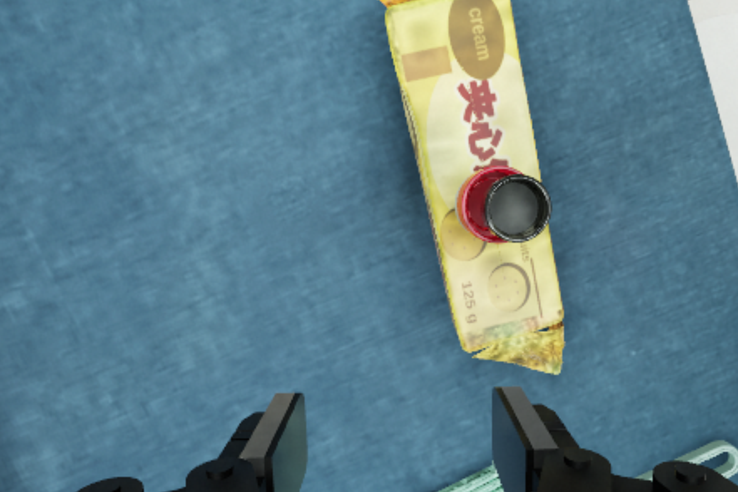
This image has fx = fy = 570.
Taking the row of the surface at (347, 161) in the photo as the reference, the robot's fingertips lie below it.
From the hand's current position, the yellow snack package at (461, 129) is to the right.
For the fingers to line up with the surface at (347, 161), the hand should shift 26 millimetres left.
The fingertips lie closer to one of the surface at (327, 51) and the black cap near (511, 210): the black cap near (511, 210).
